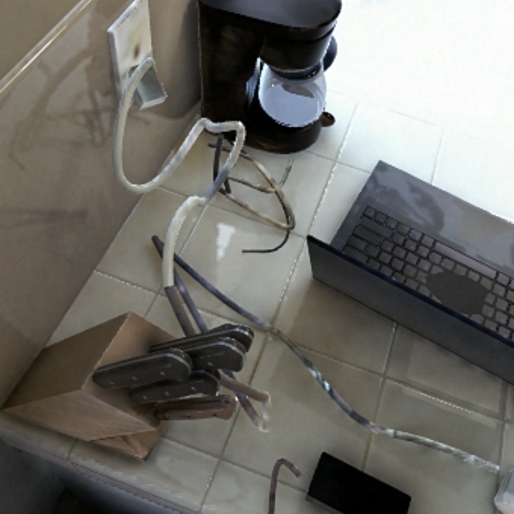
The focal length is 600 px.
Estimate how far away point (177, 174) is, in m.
0.889
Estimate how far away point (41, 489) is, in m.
0.892
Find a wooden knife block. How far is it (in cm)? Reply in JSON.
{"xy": [65, 372], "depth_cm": 55.9}
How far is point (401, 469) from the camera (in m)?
0.680
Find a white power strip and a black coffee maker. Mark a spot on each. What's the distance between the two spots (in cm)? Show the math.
White power strip: pixel (511, 499), depth ≈ 65.0 cm
Black coffee maker: pixel (280, 30), depth ≈ 75.9 cm
Gap across the image ≈ 59.4 cm
Depth gap = 75.9 - 65.0 = 10.9 cm
Total distance = √(gap across the image² + depth gap²) = √(59.4² + 10.9²) = 60.4 cm
